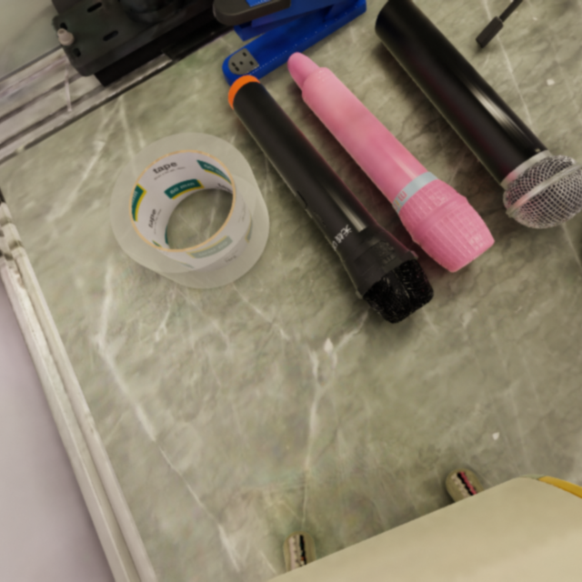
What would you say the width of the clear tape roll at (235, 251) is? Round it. 12 centimeters.
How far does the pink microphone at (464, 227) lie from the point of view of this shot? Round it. 22 centimeters.
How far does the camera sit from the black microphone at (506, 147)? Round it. 23 centimeters.
